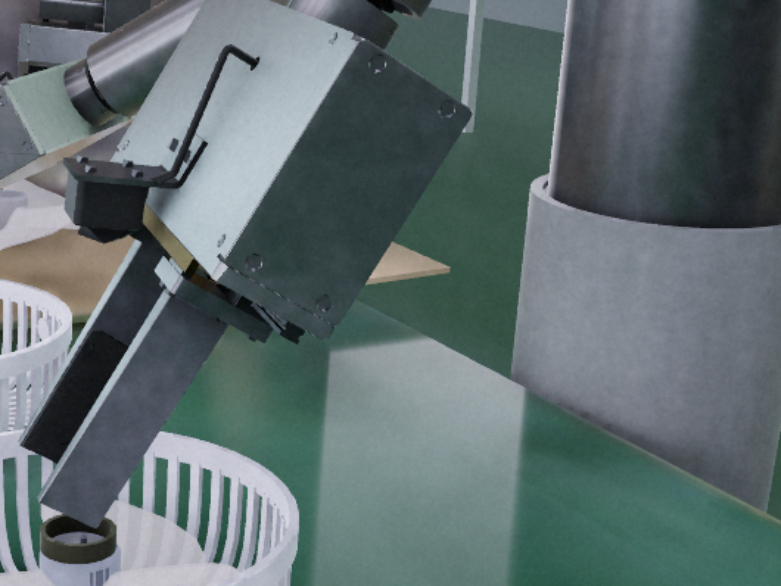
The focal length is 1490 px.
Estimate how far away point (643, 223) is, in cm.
79.3
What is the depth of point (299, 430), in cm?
78.6
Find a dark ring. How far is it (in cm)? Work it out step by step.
Position in the image: (69, 554)
Edges: (39, 538), (116, 538)
Apparent size = 116 - 39 = 77 px
Physical size ≈ 2.8 cm
Distance from the camera = focal length × physical size / apparent size = 1490 × 2.8 / 77 = 54.2 cm
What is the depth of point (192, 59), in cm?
55.6
